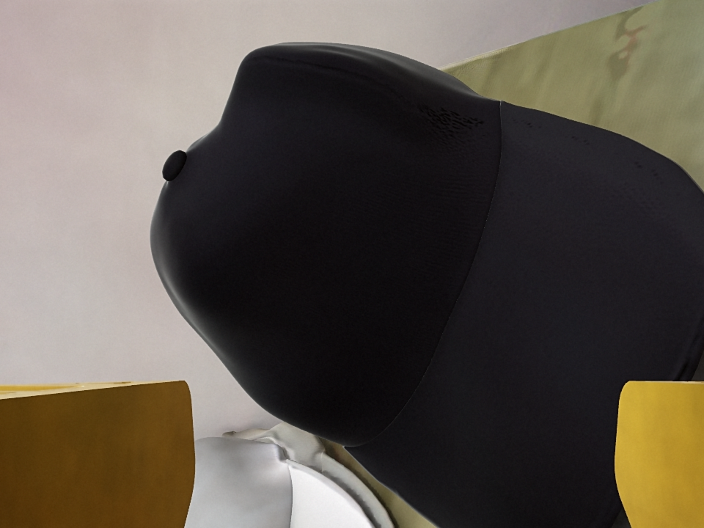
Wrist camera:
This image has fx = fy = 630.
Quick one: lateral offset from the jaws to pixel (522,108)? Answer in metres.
I need to move sideways to line up with pixel (522,108), and the move is 0.058 m right.
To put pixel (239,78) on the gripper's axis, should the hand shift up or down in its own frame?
For pointing at pixel (239,78), the required vertical shift in the gripper's own frame is up.
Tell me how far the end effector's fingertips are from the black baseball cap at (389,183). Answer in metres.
The Euclidean distance from the gripper fingertips to the black baseball cap at (389,183) is 0.169 m.
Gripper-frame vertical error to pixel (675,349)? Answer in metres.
The up/down move of the end effector in its own frame that lines it up with pixel (675,349) is 0.023 m down.
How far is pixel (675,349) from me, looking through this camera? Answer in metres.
Pixel (675,349) is at a depth of 0.169 m.
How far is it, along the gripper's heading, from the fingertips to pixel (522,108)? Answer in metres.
For the fingertips to be even with pixel (522,108), the arm must advance 0.189 m.
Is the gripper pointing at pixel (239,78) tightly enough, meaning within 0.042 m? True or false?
False.
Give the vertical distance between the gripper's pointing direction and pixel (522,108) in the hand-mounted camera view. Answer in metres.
Seen from the wrist camera, pixel (522,108) sits off the gripper axis vertically, at 0.041 m up.
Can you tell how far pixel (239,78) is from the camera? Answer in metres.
Looking through the camera, pixel (239,78) is about 0.269 m away.
